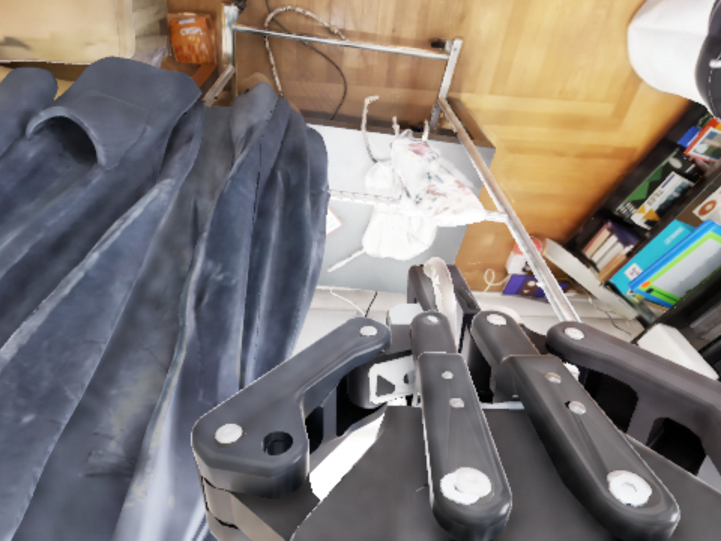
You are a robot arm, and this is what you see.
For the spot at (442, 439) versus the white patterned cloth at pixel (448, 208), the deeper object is the white patterned cloth at pixel (448, 208).
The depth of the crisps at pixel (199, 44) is one thousand four hundred seventeen millimetres.
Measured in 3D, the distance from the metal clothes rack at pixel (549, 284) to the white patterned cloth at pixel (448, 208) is two hundred forty-two millimetres.
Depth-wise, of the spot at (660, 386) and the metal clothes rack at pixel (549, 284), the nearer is the spot at (660, 386).
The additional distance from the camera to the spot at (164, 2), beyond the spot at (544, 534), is one thousand two hundred seventy-five millimetres.
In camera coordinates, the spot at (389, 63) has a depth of one thousand five hundred twenty-seven millimetres.
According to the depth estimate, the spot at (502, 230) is one thousand nine hundred seventy-six millimetres from the camera.
